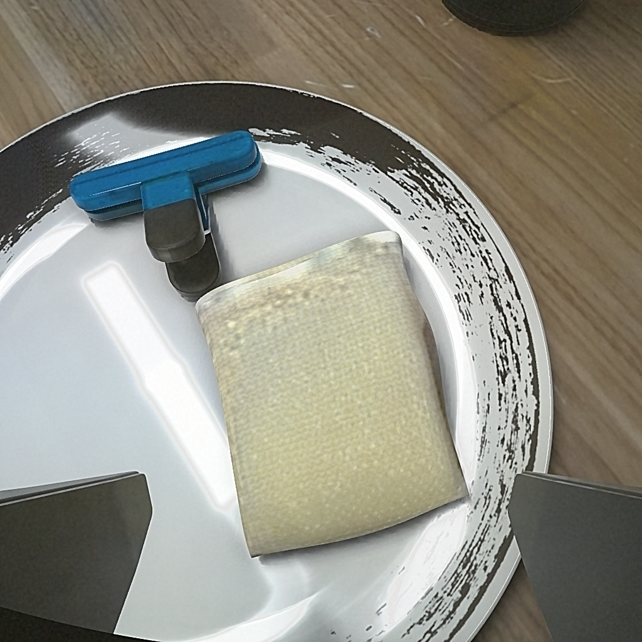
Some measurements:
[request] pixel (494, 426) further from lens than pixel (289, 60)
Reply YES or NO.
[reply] NO
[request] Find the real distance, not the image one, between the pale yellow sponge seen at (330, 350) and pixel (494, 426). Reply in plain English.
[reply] Estimated: 6.7cm.
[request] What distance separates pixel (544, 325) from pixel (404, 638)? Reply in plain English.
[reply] It comes to 12.8cm.
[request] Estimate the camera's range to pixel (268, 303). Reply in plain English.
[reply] Roughly 22.6cm from the viewpoint.
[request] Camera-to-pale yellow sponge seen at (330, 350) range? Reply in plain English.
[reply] 21.4cm.
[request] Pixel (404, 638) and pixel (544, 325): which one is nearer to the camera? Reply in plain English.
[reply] That's pixel (404, 638).
